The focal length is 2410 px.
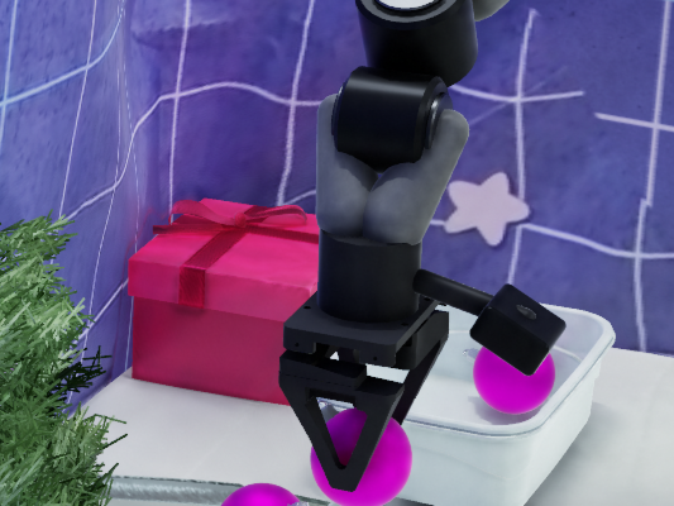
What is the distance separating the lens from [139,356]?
174.9 cm

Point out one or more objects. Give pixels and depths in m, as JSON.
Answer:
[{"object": "red gift box", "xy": [263, 272], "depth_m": 1.712}]

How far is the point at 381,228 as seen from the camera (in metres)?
1.304

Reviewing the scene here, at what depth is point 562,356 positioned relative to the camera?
173.1 centimetres

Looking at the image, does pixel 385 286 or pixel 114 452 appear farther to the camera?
pixel 114 452

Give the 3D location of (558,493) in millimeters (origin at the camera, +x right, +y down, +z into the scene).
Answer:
(147, 161, 1608)

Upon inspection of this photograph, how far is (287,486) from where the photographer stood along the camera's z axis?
5.255 ft

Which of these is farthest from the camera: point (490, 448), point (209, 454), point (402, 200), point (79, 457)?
point (209, 454)

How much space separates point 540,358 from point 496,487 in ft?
0.916

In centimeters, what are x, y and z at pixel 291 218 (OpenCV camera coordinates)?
(-3.4, -2.6, 181.8)

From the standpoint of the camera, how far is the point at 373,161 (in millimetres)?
1319

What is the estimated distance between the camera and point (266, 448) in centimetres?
165.5

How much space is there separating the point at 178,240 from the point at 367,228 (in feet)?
1.549

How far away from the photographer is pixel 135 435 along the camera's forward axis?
166.6 cm

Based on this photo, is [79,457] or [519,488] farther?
[519,488]

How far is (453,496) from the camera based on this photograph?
5.150 ft

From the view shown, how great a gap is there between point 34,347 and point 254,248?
776mm

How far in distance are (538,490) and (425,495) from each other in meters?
0.084
